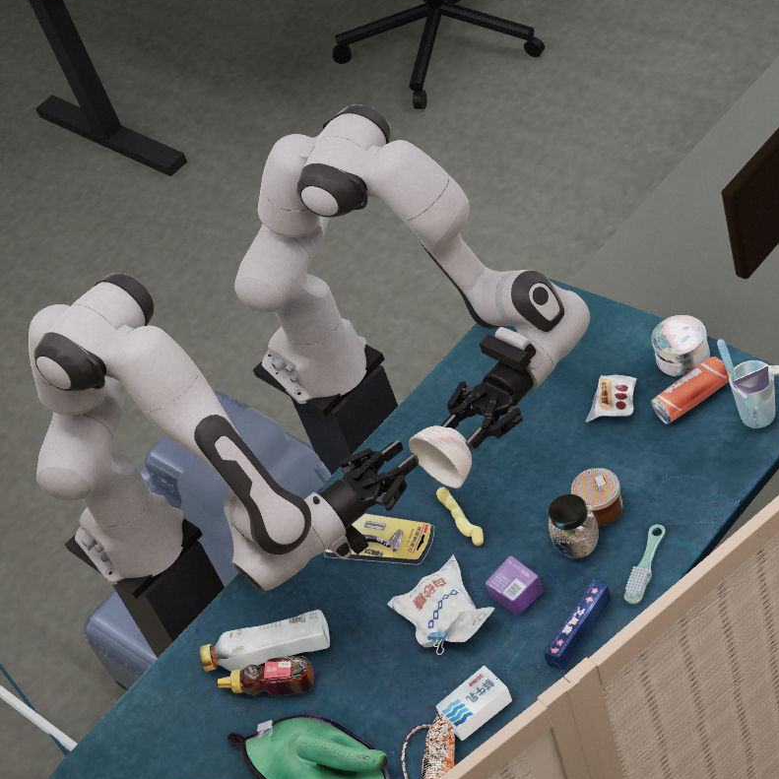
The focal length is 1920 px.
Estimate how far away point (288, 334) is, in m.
3.620
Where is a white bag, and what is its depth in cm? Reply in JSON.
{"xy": [454, 606], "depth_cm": 324.6}
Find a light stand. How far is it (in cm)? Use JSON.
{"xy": [772, 184], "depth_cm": 252.6}
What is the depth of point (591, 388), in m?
3.598
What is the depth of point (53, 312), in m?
3.088
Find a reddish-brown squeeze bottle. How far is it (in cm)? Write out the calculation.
Position in the image: (253, 681)
Edges: (239, 679), (314, 673)
Apparent size = √((314 - 239)² + (679 - 673)²) = 75 px
Actual size ≈ 12.6 cm
Depth = focal length · actual size / apparent size = 1920 · 12.6 / 75 = 322.6 cm
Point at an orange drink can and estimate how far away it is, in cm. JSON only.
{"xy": [696, 383], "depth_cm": 348.2}
